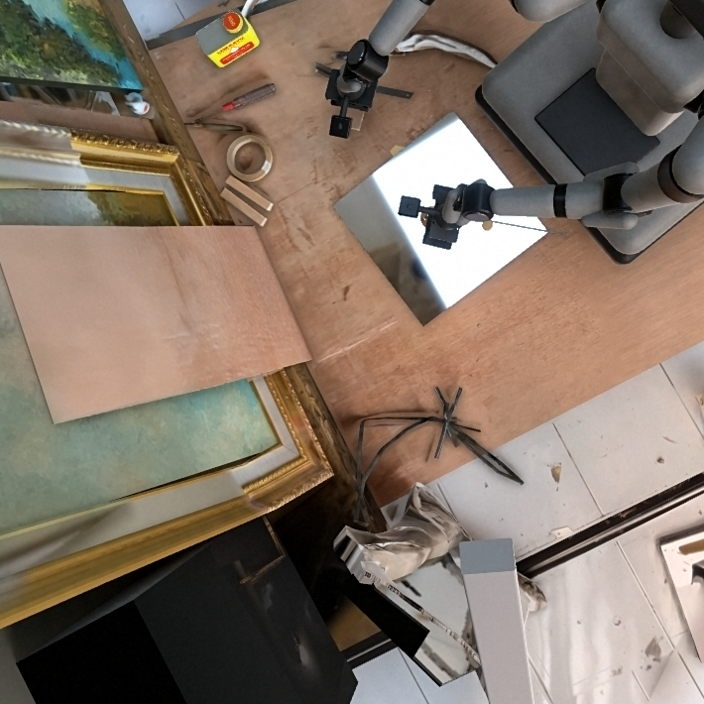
The scene depth at the black plastic strap at (452, 427) is 2.0 m.
The scene depth at the leaning plywood panel at (181, 334) is 1.7 m.
The scene depth at the yellow glue can at (245, 39) is 2.0 m.
The scene depth at the white cloth strip at (463, 50) is 2.0 m.
